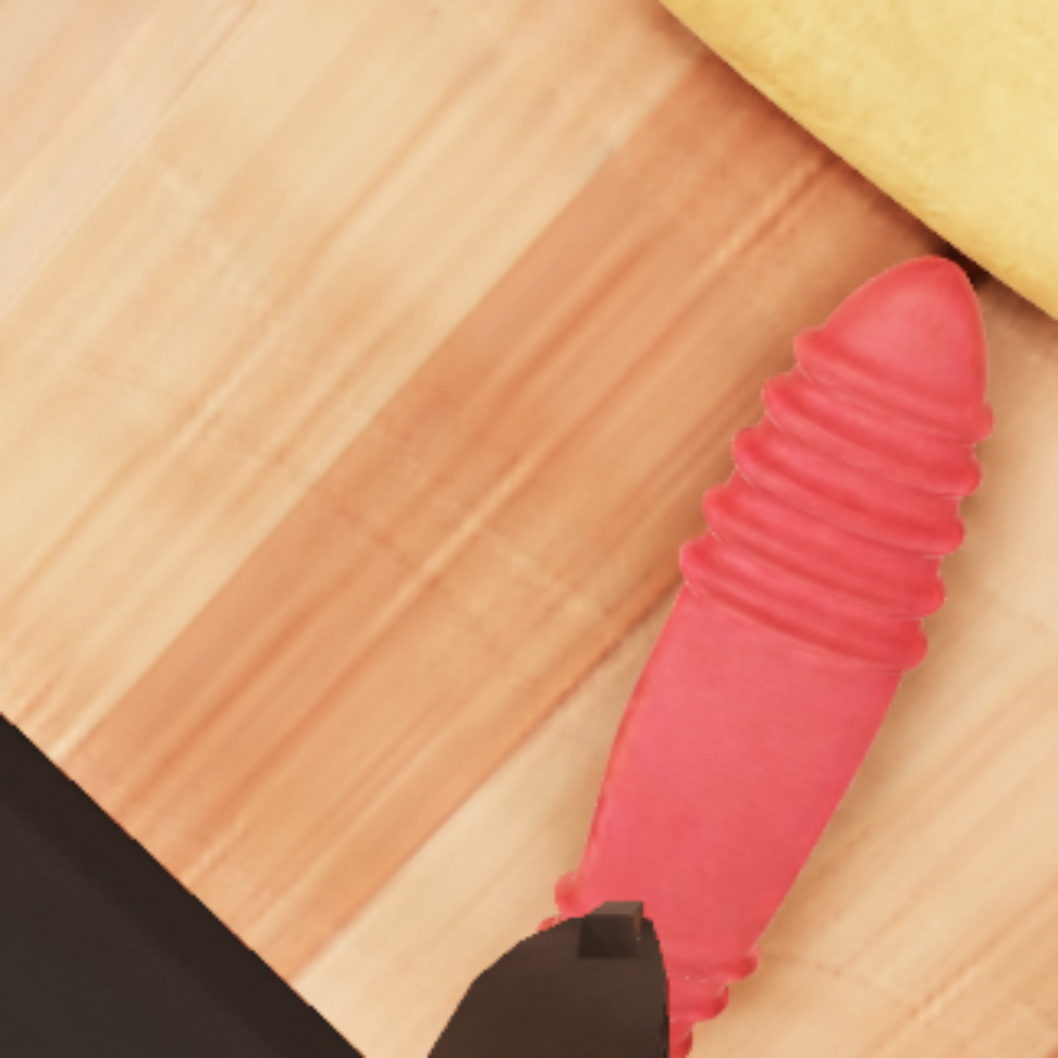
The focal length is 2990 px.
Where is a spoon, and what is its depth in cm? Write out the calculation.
Pixel: (755, 775)
Edge pixels: (675, 601), (891, 701)
Span in the image = sqrt((891 - 675)^2 + (701 - 601)^2) = 238 px
True span ≈ 2.1 cm
Distance = focal length * true span / span in the image = 2990 * 2.1 / 238 = 26.4 cm
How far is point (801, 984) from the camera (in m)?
0.29
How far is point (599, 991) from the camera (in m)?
0.19
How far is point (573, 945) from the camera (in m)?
0.20
